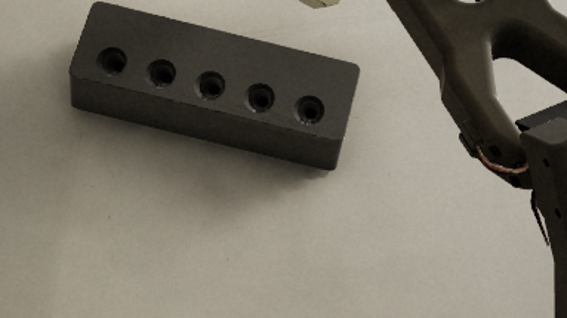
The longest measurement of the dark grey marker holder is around 6 inches.
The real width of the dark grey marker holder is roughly 2 inches.
